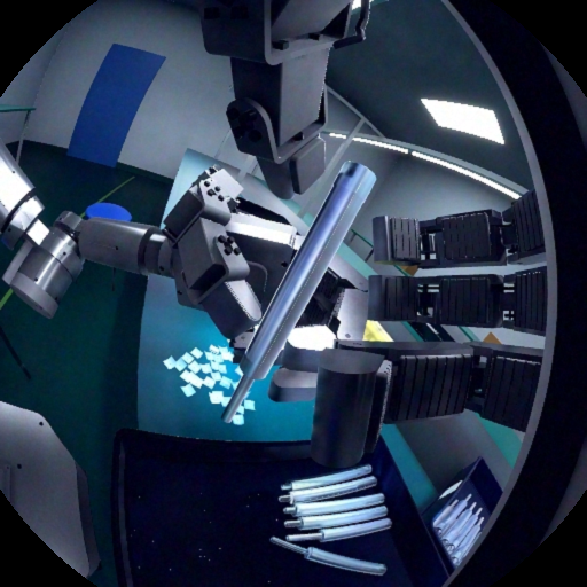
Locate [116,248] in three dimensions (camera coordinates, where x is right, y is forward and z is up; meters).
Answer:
(-0.167, 0.184, 0.043)

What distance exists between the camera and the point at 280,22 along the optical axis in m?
0.03

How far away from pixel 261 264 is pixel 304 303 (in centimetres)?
8.9

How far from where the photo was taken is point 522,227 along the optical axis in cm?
6.2

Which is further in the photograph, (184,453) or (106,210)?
(106,210)

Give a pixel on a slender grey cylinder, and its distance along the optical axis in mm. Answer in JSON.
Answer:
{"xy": [319, 554], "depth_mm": 139}

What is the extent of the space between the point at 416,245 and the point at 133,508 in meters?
0.29

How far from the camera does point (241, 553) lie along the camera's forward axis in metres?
0.13

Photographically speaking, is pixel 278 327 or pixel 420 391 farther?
pixel 278 327

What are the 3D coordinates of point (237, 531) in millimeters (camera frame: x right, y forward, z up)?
(-52, 146, -223)

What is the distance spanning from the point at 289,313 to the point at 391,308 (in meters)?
0.05

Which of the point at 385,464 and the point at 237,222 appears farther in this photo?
the point at 385,464

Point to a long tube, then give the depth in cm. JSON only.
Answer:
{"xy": [326, 245], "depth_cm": 10.1}

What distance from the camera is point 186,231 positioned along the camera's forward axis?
0.400ft

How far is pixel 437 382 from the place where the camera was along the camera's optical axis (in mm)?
62

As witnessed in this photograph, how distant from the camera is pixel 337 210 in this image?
0.10 meters

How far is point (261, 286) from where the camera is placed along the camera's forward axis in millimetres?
199

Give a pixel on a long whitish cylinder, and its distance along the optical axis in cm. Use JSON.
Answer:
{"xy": [338, 531], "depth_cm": 16.9}

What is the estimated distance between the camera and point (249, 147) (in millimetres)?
69

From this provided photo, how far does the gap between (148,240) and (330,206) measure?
0.18m
